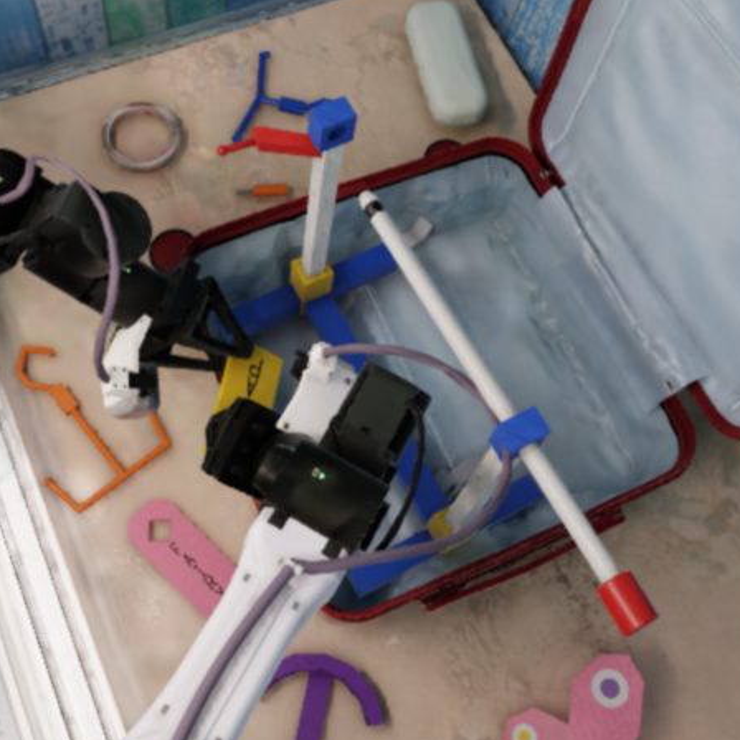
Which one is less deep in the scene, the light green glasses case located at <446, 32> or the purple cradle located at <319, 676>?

purple cradle

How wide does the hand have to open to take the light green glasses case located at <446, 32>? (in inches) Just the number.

2.8

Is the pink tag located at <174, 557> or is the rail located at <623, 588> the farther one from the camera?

pink tag

